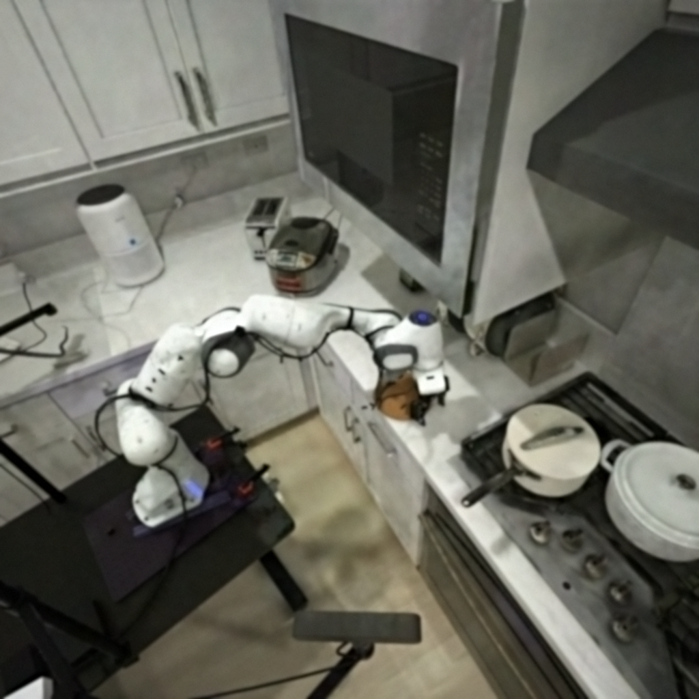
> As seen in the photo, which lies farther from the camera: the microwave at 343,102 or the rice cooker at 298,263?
I'd go with the rice cooker.
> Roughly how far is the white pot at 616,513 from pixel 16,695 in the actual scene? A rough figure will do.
About 1.31 m, straight-line.
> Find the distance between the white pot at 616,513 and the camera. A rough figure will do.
Looks like 0.97 m.
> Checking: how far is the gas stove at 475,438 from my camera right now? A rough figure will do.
Roughly 1.19 m from the viewpoint.
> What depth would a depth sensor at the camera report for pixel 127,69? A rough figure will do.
Somewhere near 1.39 m.
